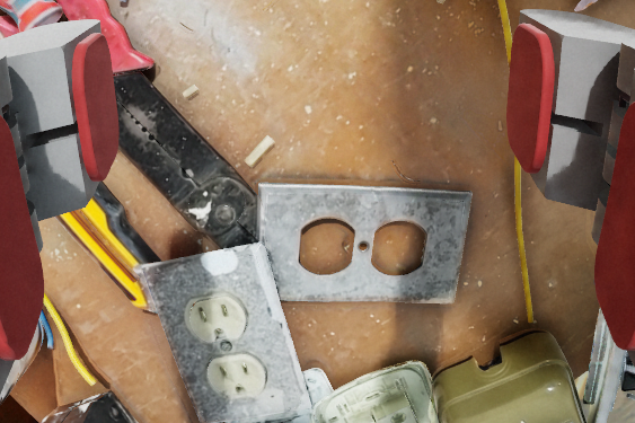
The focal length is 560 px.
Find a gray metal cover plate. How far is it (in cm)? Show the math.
Pixel: (365, 278)
Edge pixels: (265, 241), (463, 247)
Apparent size = sqrt((463 - 265)**2 + (247 - 241)**2) = 198 px
Actual size ~ 11.1 cm
Depth = focal length * actual size / apparent size = 560 * 11.1 / 198 = 31.4 cm
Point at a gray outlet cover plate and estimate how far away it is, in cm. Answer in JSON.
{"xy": [212, 333], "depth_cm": 29.8}
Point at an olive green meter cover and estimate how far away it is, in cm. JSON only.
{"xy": [501, 407], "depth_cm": 27.4}
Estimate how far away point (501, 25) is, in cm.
27.8
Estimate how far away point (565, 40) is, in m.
0.097
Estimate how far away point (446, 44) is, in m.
0.282
